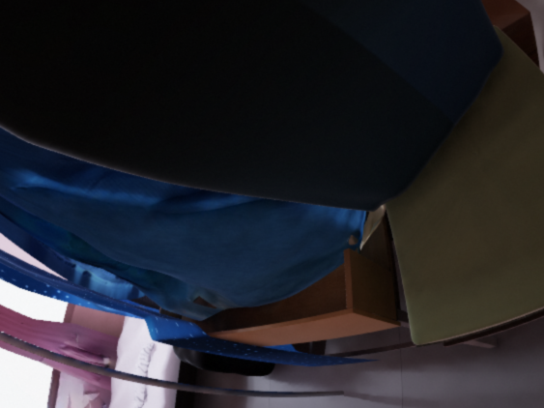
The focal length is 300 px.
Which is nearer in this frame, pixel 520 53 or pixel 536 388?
pixel 520 53

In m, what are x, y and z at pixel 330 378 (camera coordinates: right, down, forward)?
(0.284, 0.832, 1.230)

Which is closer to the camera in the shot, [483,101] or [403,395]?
[483,101]

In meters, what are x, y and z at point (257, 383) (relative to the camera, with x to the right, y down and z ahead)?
(-0.084, 1.071, 1.550)

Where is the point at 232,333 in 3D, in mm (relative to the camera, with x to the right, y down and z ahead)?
(-77, 251, 538)

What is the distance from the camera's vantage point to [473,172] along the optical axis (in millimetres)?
273

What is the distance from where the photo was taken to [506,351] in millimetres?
723

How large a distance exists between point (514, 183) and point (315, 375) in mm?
1383

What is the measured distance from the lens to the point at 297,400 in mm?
1295

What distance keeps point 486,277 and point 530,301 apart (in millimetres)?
53

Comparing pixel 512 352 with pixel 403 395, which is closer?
pixel 512 352

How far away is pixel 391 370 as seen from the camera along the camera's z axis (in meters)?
1.035

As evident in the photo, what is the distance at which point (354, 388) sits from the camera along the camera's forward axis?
111.7 centimetres

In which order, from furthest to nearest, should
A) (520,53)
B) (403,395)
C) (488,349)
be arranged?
(403,395)
(488,349)
(520,53)

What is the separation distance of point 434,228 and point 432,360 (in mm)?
972

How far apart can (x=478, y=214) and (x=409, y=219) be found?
85 mm

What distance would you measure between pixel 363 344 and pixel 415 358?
0.868 ft

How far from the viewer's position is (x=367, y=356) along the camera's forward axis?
1.154 m

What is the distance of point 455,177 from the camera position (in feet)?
0.949

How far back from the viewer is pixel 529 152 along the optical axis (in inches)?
8.81

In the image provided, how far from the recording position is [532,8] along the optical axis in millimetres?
518

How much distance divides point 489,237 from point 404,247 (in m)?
0.100

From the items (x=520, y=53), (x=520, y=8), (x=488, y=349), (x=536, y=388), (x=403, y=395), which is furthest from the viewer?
(x=403, y=395)
